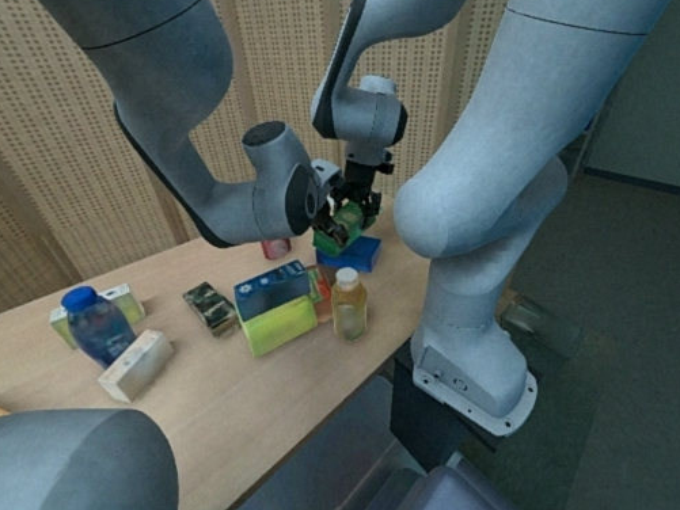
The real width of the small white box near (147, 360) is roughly 6.7 cm.
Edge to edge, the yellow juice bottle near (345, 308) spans 6.5 cm.
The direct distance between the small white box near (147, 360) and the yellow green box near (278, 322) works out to 23.3 cm.
